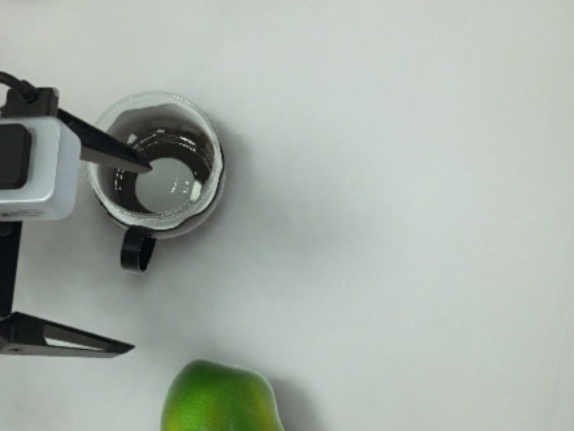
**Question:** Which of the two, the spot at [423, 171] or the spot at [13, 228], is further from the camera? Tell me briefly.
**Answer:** The spot at [423, 171], by depth.

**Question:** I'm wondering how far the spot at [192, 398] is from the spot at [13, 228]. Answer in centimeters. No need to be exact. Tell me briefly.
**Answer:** Roughly 15 centimetres.

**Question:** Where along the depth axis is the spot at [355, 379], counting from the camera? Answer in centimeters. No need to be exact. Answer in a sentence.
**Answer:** That's 115 centimetres.

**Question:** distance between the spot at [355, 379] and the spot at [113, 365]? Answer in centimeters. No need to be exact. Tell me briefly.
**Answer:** approx 13 centimetres

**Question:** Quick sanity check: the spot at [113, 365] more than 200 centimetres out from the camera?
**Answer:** no

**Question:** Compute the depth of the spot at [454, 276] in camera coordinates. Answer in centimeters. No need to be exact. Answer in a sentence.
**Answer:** It's about 116 centimetres away.

